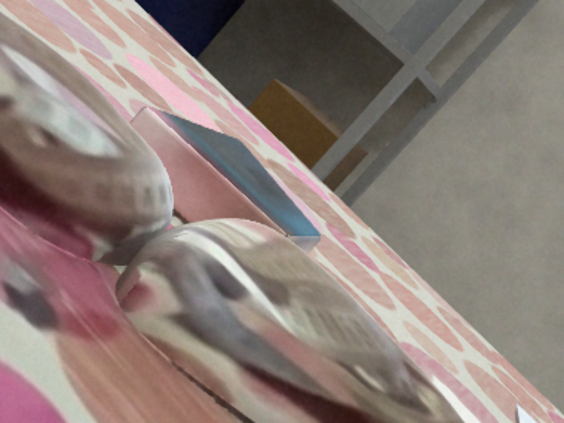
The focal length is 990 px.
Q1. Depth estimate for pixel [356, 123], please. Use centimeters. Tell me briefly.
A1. 210.6 cm, roughly.

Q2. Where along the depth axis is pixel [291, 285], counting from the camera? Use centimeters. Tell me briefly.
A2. About 32.8 cm.

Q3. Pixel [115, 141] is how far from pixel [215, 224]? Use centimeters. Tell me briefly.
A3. ~5.7 cm

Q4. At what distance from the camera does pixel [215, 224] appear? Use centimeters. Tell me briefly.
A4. Close to 34.2 cm.

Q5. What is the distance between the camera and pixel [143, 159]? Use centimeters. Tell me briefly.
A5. 31.2 cm.

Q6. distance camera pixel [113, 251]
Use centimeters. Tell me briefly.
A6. About 29.8 cm.

